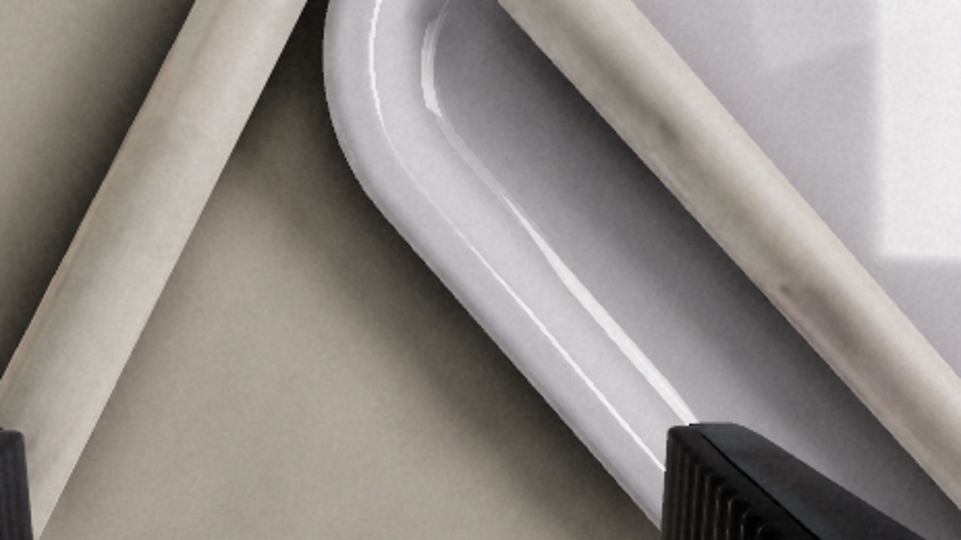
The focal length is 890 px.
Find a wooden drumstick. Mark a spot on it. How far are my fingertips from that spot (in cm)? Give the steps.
Where the fingertips would meet: pixel (342, 531), depth ≈ 8.0 cm
Wooden drumstick: pixel (802, 244), depth ≈ 13.8 cm
Ahead = object depth - fingertip depth = 13.8 - 8.0 = 5.8 cm
Right of the fingertips ≈ 6.9 cm
Down from the fingertips ≈ -2.2 cm
Total distance = √(ahead² + right² + down²) = √(5.8² + 6.9² + (-2.2)²) = 9.3 cm
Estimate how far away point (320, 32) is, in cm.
13.9
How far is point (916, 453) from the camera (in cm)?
15.3
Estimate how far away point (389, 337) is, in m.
0.14
